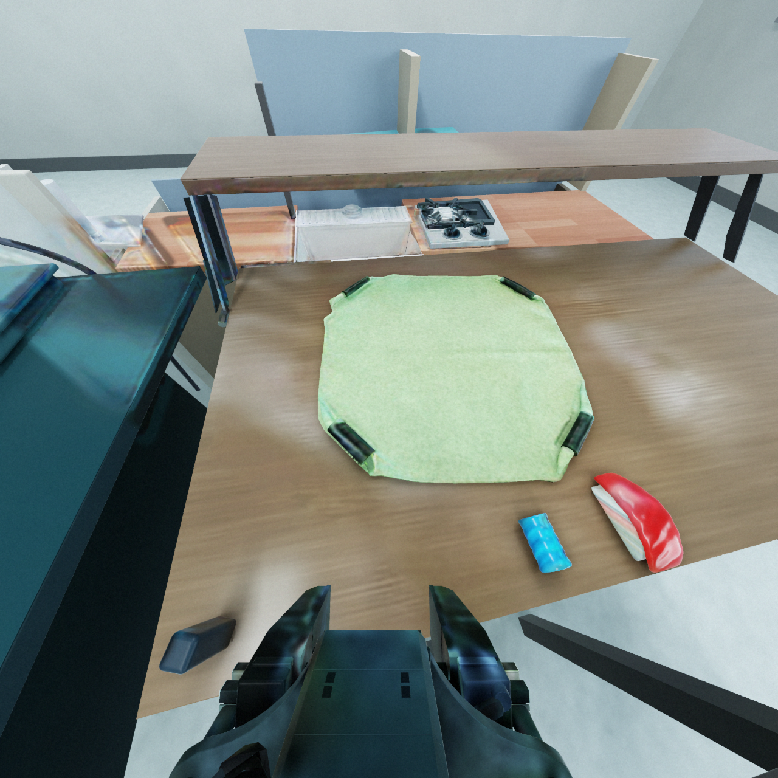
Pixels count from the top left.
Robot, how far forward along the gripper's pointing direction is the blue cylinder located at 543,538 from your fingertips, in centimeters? 5.9 cm more.
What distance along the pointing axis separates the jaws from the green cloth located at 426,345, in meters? 0.164 m along the approach axis.
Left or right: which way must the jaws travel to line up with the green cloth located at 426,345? Hmm, right.
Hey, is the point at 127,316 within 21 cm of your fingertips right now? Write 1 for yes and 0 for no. 0
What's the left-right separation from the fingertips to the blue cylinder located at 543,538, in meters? 0.119 m to the right, roughly.
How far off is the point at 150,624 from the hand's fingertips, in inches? The fingertips are 15.7 in from the point at 150,624.
